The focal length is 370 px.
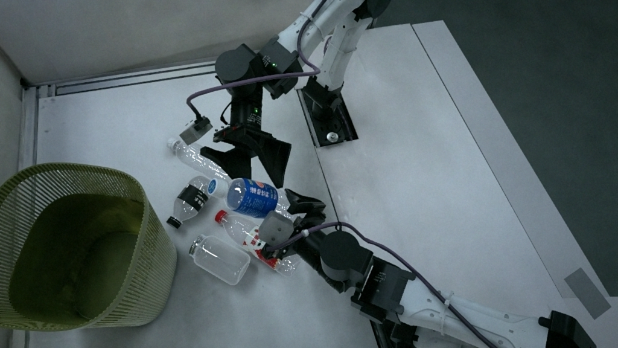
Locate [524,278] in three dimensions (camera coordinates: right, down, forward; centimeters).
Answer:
(53.1, 25.8, 90.3)

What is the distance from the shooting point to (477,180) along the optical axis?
101.3 centimetres

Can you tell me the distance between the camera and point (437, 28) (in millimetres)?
1267

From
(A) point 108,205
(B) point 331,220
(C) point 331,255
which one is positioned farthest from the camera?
(B) point 331,220

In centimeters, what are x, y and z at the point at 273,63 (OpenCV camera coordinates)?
(-6.4, -20.1, 66.7)

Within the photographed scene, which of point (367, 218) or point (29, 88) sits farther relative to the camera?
point (29, 88)

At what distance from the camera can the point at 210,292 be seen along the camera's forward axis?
0.826 meters

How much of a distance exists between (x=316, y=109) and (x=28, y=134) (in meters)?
0.762

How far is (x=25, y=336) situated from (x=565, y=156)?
2411 mm

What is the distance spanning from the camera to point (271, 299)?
32.71 inches

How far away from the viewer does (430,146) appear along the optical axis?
1.049 m

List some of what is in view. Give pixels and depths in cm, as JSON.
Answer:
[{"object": "olive green bin", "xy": [125, 258], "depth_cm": 83.7}, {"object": "plastic bottle", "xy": [198, 193], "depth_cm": 86.3}]

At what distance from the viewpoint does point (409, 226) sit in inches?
36.81

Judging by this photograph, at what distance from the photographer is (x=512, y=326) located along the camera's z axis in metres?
0.463

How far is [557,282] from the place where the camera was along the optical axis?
908 millimetres

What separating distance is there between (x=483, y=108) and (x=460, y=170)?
0.248 m

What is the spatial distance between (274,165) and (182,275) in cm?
39.2

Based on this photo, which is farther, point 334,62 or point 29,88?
point 29,88
